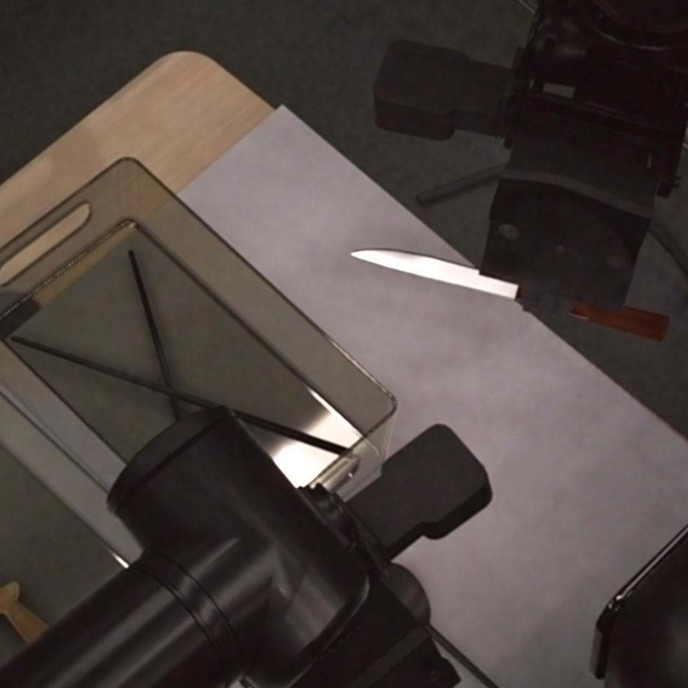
Query: How far does the camera sit from point (x=515, y=480)?
Result: 1.5 metres.
Query: From where the camera stands, is point (x=510, y=529) or point (x=636, y=628) closer?
Result: Point (x=636, y=628).
Query: How do the knife near (x=424, y=265) and point (x=365, y=561) compare, which is closer to the camera?
Result: Point (x=365, y=561).
Query: Who is nearer to the camera, point (x=563, y=190) or point (x=512, y=39)?
Result: Point (x=563, y=190).
Query: Work out how far point (x=667, y=181) is from the camera's viewpoint.
Result: 1.3 metres.
